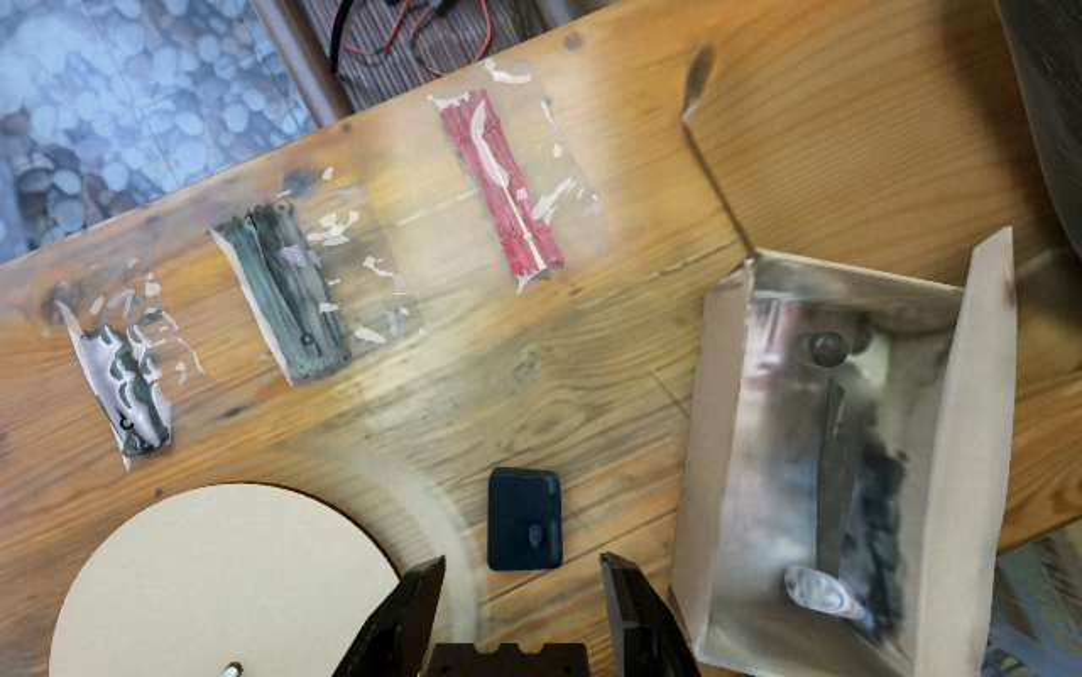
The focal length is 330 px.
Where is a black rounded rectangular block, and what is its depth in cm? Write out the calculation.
Pixel: (528, 511)
Edges: (524, 469), (524, 570)
Apparent size = 570 - 469 = 101 px
Actual size ≈ 6.0 cm
Depth = focal length × actual size / apparent size = 330 × 6.0 / 101 = 19.6 cm
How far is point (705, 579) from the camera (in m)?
0.164
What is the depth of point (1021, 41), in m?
0.186
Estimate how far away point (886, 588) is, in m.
0.178
